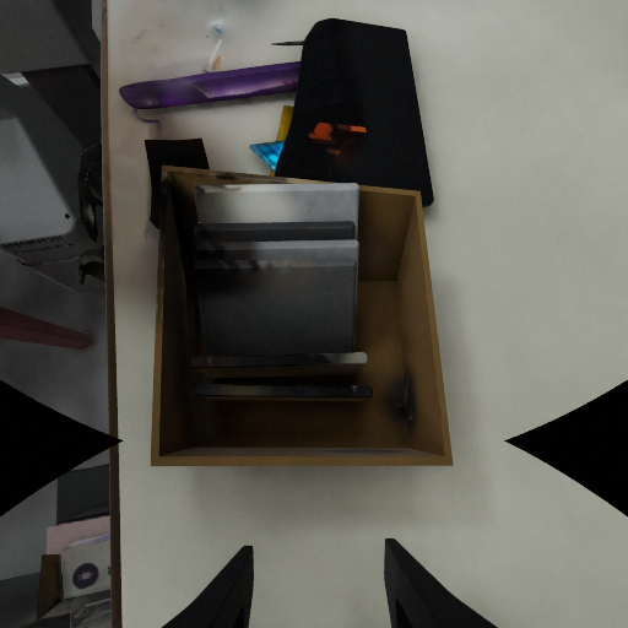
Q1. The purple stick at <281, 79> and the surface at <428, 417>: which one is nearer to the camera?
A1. The surface at <428, 417> is nearer.

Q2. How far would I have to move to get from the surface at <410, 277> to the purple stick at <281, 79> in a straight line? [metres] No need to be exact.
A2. That's roughly 0.16 m.

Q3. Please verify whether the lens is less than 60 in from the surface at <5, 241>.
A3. Yes

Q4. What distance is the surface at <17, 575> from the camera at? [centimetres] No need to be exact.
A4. Roughly 88 cm from the viewpoint.

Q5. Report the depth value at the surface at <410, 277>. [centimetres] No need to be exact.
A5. Its depth is about 17 cm.

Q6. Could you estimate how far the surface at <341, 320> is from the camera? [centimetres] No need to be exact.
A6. 17 cm from the camera.

